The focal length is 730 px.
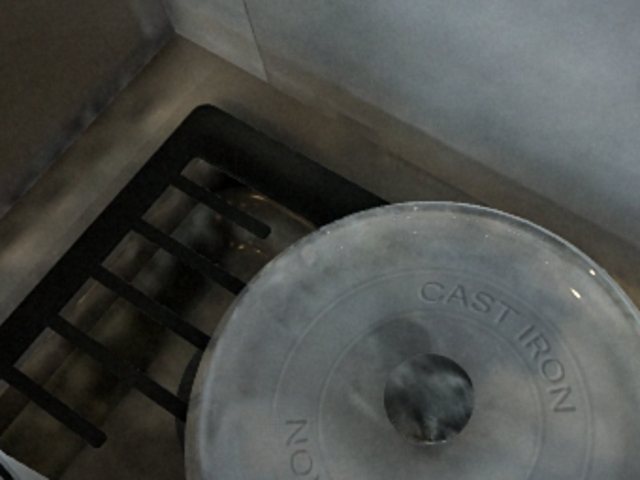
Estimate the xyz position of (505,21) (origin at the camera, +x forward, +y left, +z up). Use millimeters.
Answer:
(316, -81, 95)

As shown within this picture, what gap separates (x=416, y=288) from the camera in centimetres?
36.5

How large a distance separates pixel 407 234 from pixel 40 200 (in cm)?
26.1

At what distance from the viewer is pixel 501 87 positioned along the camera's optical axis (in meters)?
0.353

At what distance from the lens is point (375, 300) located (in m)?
0.366

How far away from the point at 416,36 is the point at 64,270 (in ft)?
0.759

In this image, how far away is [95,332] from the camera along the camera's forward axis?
44.6 centimetres

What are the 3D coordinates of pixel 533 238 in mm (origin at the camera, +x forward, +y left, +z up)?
(356, -108, 1)

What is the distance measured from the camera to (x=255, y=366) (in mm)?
358

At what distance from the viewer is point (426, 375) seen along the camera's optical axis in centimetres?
30.6

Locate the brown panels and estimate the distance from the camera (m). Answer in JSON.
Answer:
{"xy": [12, 31], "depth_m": 0.432}

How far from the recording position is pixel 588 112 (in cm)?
32.7

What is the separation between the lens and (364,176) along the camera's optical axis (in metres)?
0.477

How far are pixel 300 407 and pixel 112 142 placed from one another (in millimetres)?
257
